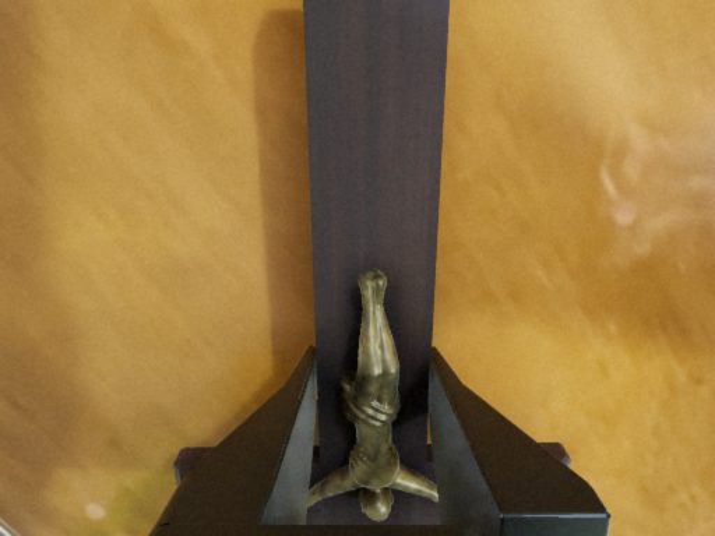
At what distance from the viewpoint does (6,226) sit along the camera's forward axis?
0.608 ft

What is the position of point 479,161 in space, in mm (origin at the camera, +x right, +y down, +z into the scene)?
(44, -38, 178)

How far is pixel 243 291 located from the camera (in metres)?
0.19

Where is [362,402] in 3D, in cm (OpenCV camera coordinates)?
(0.1, 4.0, 14.9)

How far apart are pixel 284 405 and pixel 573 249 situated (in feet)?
0.41

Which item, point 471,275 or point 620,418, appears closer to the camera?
point 471,275

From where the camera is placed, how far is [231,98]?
0.558 feet

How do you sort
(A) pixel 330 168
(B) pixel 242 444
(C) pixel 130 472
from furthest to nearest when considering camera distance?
(C) pixel 130 472, (A) pixel 330 168, (B) pixel 242 444

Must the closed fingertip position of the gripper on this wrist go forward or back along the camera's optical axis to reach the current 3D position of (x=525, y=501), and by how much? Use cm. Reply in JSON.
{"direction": "back", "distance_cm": 7.6}

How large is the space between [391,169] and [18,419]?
7.78 inches

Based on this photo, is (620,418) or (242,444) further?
(620,418)

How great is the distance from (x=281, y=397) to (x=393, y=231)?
56mm

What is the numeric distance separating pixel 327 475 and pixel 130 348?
0.10 meters

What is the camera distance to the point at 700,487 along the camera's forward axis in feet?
0.75

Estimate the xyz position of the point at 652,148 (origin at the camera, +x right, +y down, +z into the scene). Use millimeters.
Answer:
(105, -43, 176)

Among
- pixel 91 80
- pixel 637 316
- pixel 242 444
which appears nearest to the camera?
pixel 242 444

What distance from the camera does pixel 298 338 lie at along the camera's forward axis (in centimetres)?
20.2

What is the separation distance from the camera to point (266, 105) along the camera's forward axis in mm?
171

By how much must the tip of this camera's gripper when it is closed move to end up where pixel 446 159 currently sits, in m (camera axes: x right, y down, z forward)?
(0.027, -0.078, 0.008)

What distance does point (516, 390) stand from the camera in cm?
21.1

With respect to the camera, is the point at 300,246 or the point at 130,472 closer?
the point at 300,246

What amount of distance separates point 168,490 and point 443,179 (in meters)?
0.19

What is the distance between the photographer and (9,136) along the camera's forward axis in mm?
174

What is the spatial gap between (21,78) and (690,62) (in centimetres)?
22.6

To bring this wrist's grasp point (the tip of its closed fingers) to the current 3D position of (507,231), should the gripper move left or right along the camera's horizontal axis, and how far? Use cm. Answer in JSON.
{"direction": "right", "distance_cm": 5.1}

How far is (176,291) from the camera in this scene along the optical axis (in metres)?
0.19

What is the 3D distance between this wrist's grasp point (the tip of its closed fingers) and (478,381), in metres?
0.06
